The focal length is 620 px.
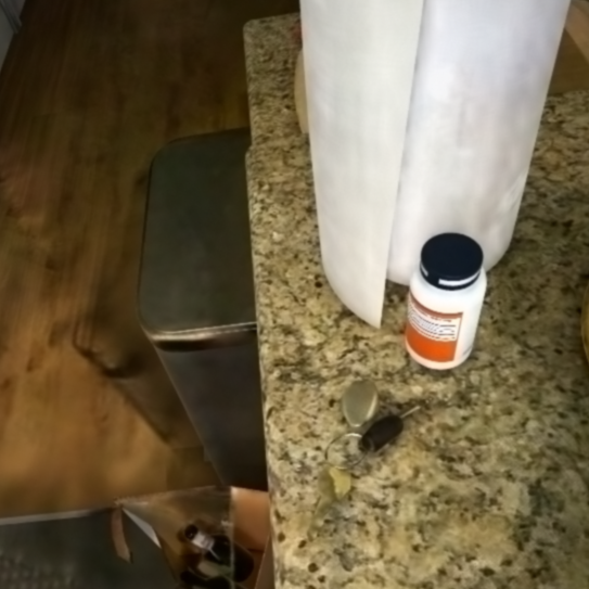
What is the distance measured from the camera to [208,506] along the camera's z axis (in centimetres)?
114.9

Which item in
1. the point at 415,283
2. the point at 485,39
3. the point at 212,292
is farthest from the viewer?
the point at 212,292

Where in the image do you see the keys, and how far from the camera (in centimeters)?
[392,427], 44.7 centimeters

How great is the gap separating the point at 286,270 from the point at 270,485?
196 mm

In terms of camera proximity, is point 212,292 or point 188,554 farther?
point 188,554

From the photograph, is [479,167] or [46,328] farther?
[46,328]

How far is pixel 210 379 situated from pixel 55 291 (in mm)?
1086

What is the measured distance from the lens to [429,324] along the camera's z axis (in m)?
0.44

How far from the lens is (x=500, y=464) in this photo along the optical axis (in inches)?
16.98

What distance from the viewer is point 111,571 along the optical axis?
1345 mm

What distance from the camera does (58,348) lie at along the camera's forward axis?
174.3 centimetres

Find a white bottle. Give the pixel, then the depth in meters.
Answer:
[429, 330], 0.444 meters

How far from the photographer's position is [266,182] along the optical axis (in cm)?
63.3

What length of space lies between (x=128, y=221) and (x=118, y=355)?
0.53 m

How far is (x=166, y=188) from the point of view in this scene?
109.1 centimetres

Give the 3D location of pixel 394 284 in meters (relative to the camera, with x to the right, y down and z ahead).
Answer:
(0.084, -0.008, 0.536)

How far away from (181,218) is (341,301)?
1.874 ft

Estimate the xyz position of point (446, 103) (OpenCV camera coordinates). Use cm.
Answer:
(9.2, -11.6, 39.1)

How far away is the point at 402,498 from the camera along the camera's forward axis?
42.2 cm
